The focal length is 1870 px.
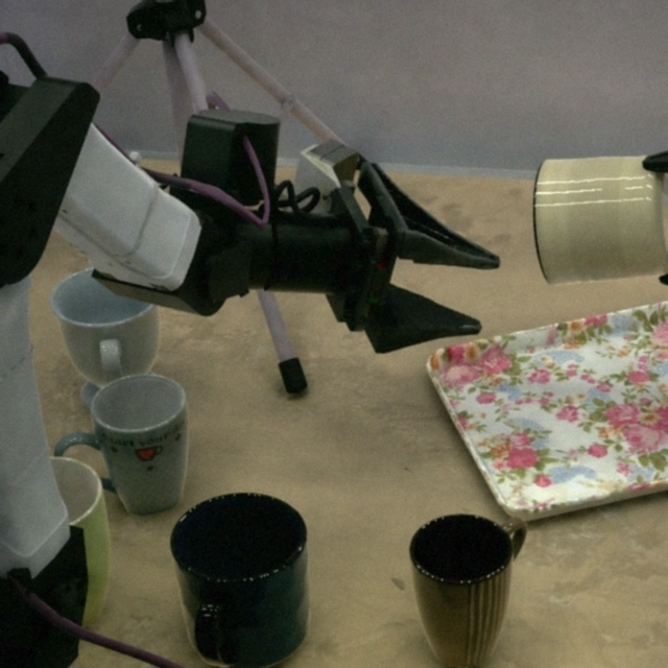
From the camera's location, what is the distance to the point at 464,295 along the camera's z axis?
159.3 cm

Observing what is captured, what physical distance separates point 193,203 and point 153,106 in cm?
60.4

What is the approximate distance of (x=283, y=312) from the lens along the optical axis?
5.213ft

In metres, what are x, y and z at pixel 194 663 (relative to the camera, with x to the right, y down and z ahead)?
(-0.093, 0.220, 1.252)

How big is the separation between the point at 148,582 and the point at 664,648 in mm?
360

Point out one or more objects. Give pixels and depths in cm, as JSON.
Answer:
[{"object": "grey blue patterned mug", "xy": [129, 433], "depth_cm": 131.9}, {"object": "tripod", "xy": [172, 28], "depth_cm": 151.4}]

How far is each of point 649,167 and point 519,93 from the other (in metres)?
0.479

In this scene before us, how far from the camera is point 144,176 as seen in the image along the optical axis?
44.64 inches

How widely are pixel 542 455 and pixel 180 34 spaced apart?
453mm

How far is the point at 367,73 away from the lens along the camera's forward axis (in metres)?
1.765

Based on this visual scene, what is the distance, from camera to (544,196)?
1296 millimetres

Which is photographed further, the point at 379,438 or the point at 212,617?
the point at 379,438

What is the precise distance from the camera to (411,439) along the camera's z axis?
4.709 ft

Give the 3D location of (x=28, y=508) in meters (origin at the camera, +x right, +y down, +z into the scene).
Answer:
(-0.177, 0.101, 1.086)

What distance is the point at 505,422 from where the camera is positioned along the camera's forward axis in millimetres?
1439

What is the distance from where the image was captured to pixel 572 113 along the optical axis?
5.722 ft

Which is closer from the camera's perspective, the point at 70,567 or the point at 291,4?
the point at 70,567

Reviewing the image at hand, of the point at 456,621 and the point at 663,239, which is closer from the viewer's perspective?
the point at 456,621
